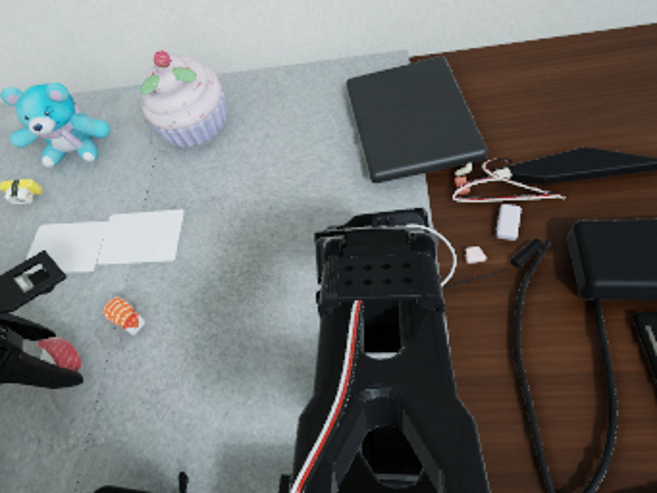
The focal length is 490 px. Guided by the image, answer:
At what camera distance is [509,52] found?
22.41 inches

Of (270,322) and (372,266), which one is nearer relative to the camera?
(372,266)

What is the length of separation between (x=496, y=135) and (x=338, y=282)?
1.183 ft

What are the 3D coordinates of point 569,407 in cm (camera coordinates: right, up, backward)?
(17.0, -11.6, -36.9)

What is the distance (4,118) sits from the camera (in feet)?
2.093

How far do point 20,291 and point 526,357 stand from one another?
15.18 inches

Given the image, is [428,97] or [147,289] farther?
[428,97]

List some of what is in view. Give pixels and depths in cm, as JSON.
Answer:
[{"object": "cupcake toy", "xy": [183, 81], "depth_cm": 50.7}, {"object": "blue toy bear", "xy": [62, 126], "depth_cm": 53.7}, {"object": "flat drive", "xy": [430, 118], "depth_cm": 50.5}, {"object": "red tuna sushi", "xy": [56, 349], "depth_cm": 38.5}]

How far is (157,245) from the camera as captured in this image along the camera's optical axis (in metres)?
0.485

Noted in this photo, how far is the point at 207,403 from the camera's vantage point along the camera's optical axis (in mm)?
396

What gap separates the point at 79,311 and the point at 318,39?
1.368 ft

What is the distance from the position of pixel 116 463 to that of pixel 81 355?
0.109m

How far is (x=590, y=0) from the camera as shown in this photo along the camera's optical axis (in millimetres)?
562

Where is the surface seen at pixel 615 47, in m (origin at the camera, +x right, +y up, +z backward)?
(0.301, 0.212, -0.551)

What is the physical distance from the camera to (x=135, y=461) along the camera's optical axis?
14.86 inches

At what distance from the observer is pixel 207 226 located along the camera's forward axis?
492 millimetres

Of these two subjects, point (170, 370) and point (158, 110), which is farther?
point (158, 110)

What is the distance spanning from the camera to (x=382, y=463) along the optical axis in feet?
0.786
